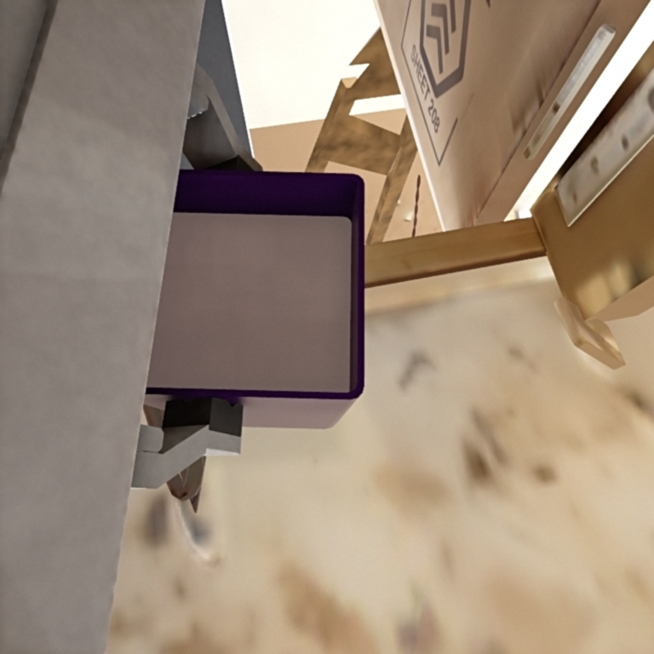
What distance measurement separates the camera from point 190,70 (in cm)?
13.4

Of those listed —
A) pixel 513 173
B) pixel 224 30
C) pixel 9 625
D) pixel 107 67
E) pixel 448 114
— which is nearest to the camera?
pixel 9 625

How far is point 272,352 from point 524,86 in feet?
0.699

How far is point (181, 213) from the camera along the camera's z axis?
0.177 meters

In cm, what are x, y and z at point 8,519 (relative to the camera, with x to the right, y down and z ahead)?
(-5.0, 3.0, 7.6)

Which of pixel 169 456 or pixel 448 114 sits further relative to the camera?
pixel 448 114

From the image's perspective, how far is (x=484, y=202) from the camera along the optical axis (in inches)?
13.26

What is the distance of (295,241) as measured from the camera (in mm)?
173

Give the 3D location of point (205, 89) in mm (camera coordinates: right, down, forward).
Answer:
(-38, -74, 151)

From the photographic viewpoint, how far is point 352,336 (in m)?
0.153

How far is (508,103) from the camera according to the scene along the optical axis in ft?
0.925

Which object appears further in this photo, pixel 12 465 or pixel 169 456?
pixel 169 456

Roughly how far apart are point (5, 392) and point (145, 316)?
33 millimetres

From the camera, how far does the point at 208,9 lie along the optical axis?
601 millimetres

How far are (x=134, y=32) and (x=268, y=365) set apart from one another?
0.097 m

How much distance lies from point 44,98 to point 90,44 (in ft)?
0.068

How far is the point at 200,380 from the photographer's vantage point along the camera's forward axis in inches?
6.16

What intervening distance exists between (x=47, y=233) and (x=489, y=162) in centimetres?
29.3

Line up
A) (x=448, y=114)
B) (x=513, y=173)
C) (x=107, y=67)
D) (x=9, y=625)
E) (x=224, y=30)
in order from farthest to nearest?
1. (x=224, y=30)
2. (x=448, y=114)
3. (x=513, y=173)
4. (x=107, y=67)
5. (x=9, y=625)

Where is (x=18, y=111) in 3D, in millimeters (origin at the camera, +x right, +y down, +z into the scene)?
(-57, -40, 89)

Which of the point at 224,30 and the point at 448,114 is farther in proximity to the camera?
the point at 224,30

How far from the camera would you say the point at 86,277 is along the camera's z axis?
0.094m
